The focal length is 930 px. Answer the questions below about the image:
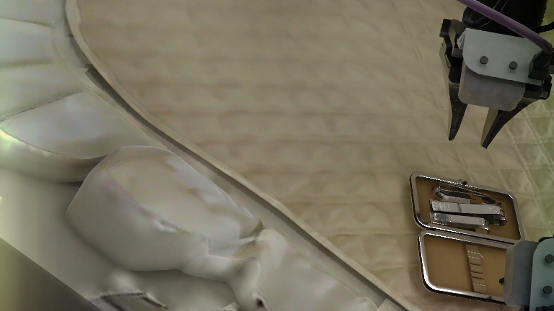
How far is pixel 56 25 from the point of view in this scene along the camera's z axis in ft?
2.709

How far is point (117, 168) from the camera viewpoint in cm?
68.1

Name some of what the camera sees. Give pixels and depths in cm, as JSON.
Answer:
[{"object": "large silver nail clipper", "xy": [493, 215], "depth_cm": 82.3}]

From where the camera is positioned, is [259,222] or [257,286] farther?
[259,222]

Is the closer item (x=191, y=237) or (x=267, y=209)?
(x=191, y=237)

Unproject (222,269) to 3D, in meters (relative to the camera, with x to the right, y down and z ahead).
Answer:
(-0.041, 0.087, 0.705)

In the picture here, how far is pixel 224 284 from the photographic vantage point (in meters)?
0.714

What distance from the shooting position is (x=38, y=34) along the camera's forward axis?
2.656ft

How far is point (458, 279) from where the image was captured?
0.774 meters

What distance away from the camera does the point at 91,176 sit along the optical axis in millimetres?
679

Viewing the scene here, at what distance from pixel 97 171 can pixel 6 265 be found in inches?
3.93

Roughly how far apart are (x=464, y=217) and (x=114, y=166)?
0.315 meters

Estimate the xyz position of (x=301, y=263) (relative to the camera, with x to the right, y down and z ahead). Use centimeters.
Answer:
(2.0, 8.7, 75.1)

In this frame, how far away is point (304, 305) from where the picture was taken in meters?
0.721

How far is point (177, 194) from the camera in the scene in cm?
69.5

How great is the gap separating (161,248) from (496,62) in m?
0.272

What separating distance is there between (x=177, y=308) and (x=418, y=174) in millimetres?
263

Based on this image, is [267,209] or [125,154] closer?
[125,154]
